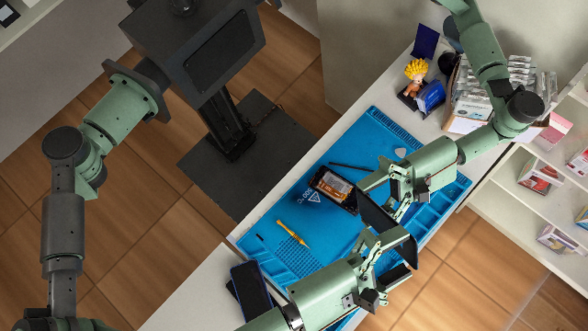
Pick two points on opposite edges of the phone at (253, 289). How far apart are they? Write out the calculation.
True span ≈ 7.9 cm
Edges: (237, 295), (266, 285)
Span in pixels = √((266 - 237)² + (295 - 285)²) = 31 px
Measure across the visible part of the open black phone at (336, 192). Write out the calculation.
True span ≈ 7.7 cm
Edges: (331, 201), (346, 178)
Span in pixels = √((346 - 331)² + (201 - 178)²) = 27 px
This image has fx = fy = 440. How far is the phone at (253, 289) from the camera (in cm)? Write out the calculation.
Distance from the camera = focal length · true span / span in pixels = 440 · 7.9 / 31 = 112.1 cm
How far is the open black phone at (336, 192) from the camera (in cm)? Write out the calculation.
Distance from the camera = focal length · true span / span in pixels = 440 · 7.7 / 27 = 125.5 cm
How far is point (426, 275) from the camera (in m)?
2.107
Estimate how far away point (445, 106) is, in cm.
125.1
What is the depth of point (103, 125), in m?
0.957
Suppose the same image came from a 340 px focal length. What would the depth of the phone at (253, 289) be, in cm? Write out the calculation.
Distance from the camera = focal length · true span / span in pixels = 340 · 7.9 / 31 = 86.6 cm
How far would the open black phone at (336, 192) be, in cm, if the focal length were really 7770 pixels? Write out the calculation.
Distance from the camera = focal length · true span / span in pixels = 7770 · 7.7 / 27 = 2215.9 cm
